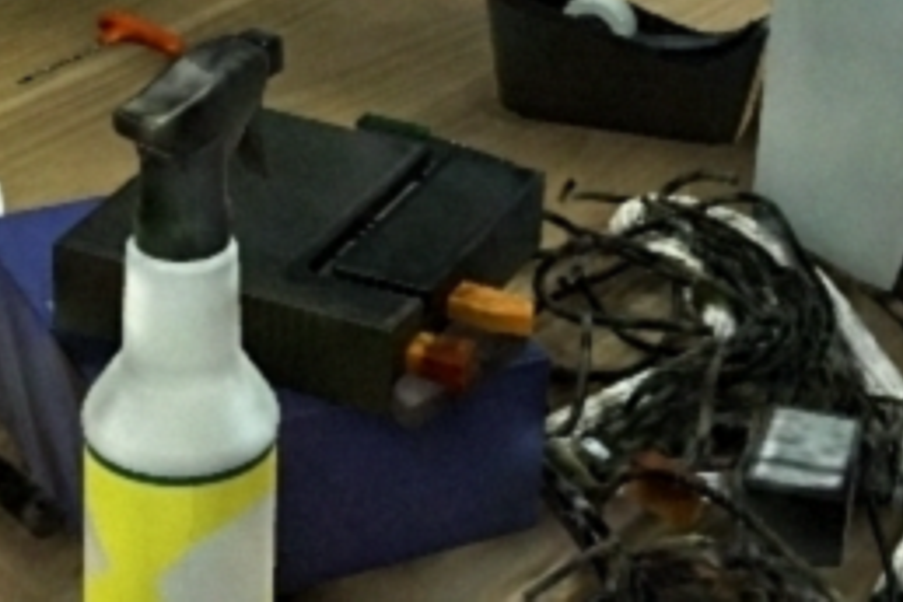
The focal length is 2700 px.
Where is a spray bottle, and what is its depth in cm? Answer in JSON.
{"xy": [211, 502], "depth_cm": 93.0}
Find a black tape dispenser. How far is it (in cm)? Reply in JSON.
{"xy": [561, 89], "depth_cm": 143.0}
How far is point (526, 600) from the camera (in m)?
1.027
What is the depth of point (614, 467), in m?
1.107
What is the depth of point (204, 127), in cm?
89.6
